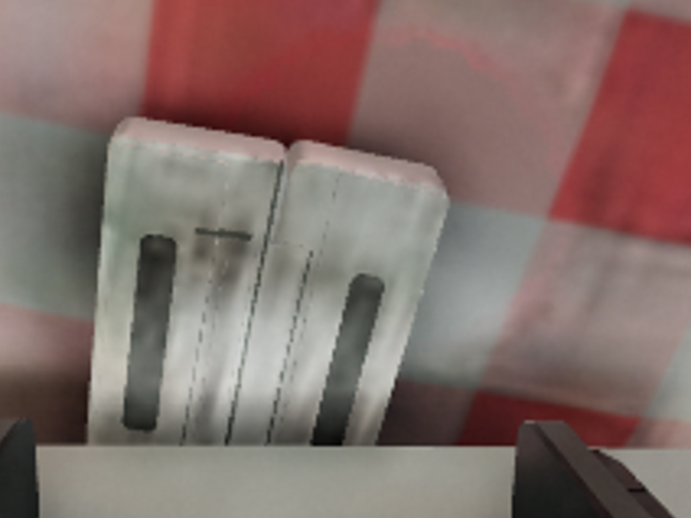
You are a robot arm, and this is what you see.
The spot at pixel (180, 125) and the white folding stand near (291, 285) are 0.036 m apart.
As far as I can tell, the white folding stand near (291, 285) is 0.158 m from the camera.
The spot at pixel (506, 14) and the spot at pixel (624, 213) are 0.047 m apart.
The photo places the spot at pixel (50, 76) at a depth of 0.150 m.
